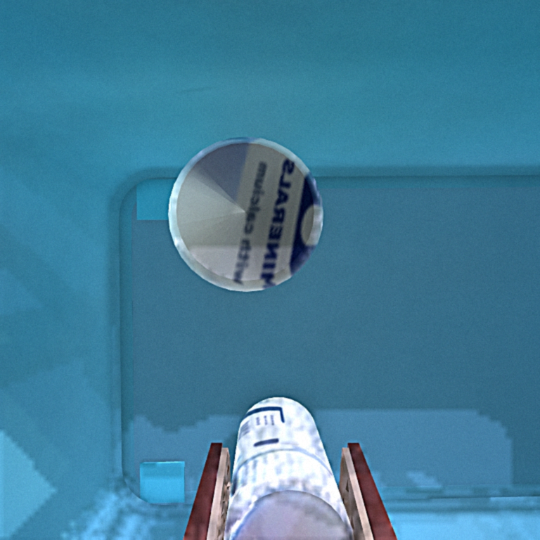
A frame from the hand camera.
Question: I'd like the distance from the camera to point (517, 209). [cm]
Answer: By my estimate, point (517, 209) is 20.2 centimeters from the camera.

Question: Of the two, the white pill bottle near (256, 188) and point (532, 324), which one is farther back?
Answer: Comparing the white pill bottle near (256, 188) with point (532, 324), the object at greater depth is point (532, 324).

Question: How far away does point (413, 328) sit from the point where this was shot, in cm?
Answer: Measured from the camera, point (413, 328) is 20.1 centimeters away.

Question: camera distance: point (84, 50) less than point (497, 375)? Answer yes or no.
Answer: yes

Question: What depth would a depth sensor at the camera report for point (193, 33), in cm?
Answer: The camera sees point (193, 33) at a depth of 9.7 centimeters.

